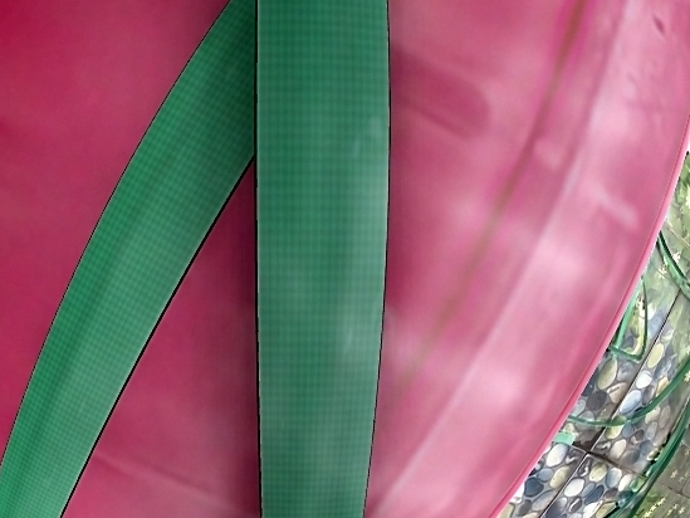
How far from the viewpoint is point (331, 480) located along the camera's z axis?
0.059 m

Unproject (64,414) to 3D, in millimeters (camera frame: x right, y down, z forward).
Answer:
(-46, 26, 64)

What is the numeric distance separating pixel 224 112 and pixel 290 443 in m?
0.046

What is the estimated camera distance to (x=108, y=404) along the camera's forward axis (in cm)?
6.5

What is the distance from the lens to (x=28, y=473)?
0.064 metres

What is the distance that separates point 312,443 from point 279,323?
0.69 inches

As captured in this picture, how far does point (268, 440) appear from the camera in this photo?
5.7cm

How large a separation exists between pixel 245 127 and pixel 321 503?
5.5 cm

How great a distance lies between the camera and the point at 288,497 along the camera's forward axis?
59 mm

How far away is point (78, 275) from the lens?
0.201 ft

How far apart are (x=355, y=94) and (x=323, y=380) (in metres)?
0.035

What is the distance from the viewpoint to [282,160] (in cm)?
5.1

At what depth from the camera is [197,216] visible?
0.205ft

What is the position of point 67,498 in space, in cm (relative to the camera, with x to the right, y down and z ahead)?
(-5.1, 4.5, 6.7)
